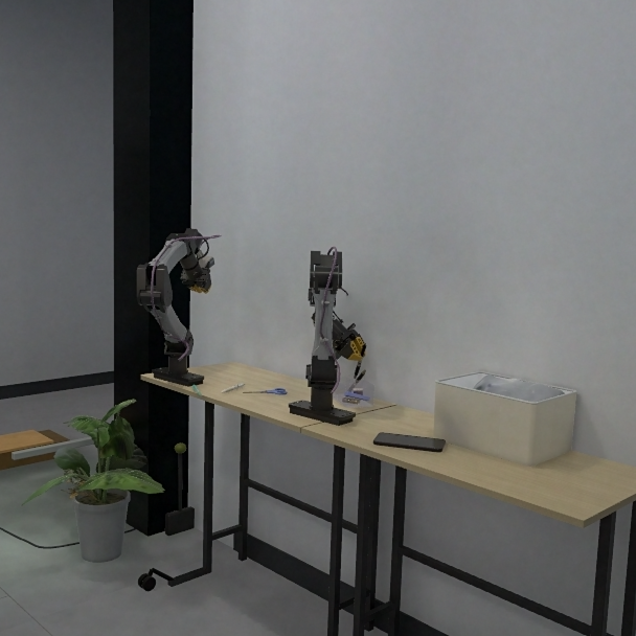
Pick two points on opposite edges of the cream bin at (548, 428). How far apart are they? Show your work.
Real size ≈ 34.2 cm
Edge pixels: (435, 404), (573, 432)
Apparent size = sqrt((573 - 435)^2 + (432 - 404)^2) = 141 px
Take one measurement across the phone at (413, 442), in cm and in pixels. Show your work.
Real size ≈ 17.3 cm
Edge pixels: (375, 438), (444, 446)
Apparent size = sqrt((444 - 375)^2 + (446 - 438)^2) = 69 px
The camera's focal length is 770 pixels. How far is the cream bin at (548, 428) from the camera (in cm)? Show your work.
Depth = focal length * real size / apparent size = 770 * 34.2 / 141 = 186.8 cm
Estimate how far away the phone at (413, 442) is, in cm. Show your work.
Depth = focal length * real size / apparent size = 770 * 17.3 / 69 = 193.1 cm
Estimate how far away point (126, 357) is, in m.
3.14
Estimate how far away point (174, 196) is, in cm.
300.9
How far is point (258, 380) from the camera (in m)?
2.63
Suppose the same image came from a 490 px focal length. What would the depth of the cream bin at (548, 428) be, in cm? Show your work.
Depth = focal length * real size / apparent size = 490 * 34.2 / 141 = 118.9 cm
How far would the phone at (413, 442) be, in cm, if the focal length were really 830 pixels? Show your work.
Depth = focal length * real size / apparent size = 830 * 17.3 / 69 = 208.1 cm
